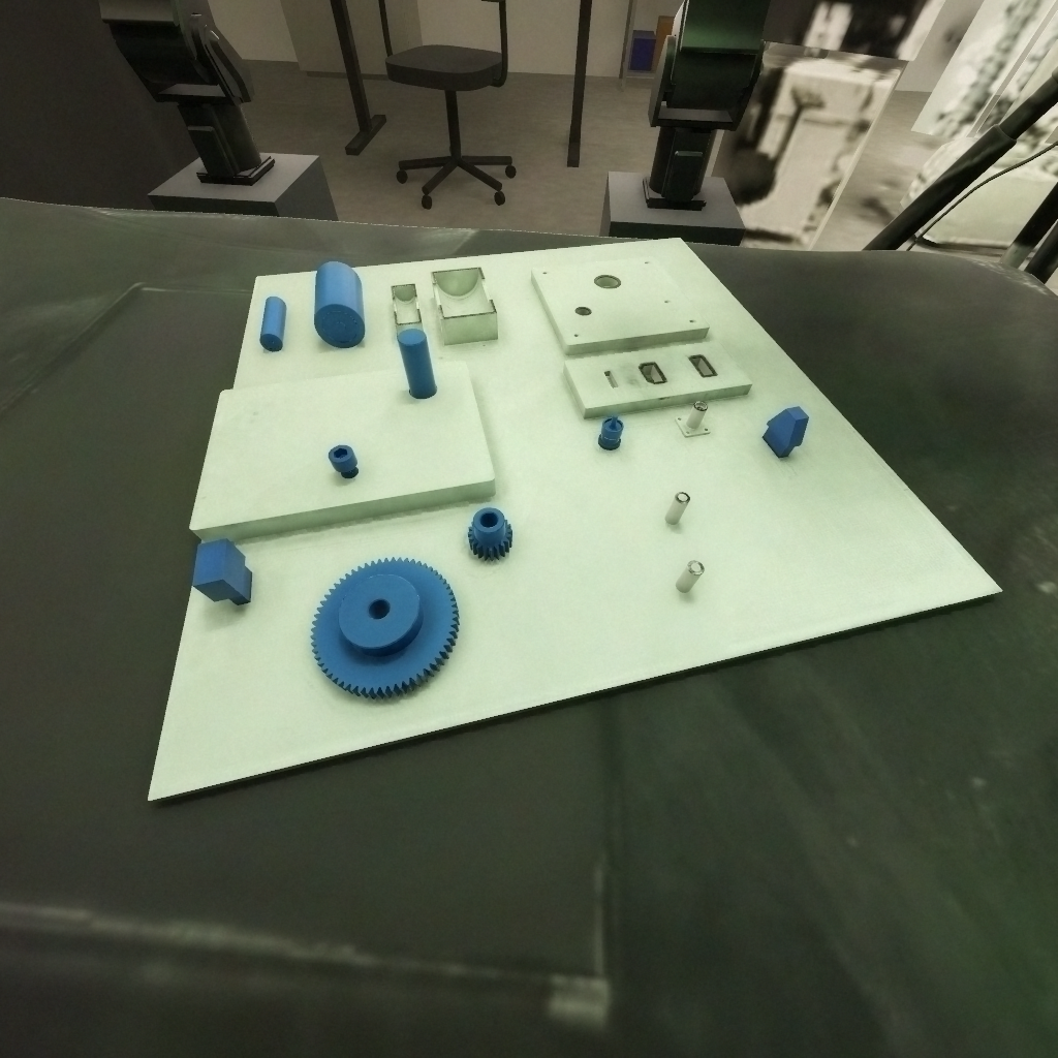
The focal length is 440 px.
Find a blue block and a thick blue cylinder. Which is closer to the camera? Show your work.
Blue block: pixel (786, 434), depth ≈ 25.1 cm
Thick blue cylinder: pixel (340, 304), depth ≈ 29.0 cm
Comparison: 25.1 < 29.0
Answer: blue block
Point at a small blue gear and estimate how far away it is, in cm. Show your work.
Location: (485, 532)
Opposite edges: (490, 507), (490, 558)
Span in pixels = 558 - 507 = 51 px
True span ≈ 2.6 cm
Depth = focal length · true span / span in pixels = 440 · 2.6 / 51 = 22.4 cm
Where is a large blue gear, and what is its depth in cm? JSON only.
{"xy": [399, 630], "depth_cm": 17.8}
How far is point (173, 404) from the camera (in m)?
0.29
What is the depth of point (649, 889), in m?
0.15
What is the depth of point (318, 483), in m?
0.23
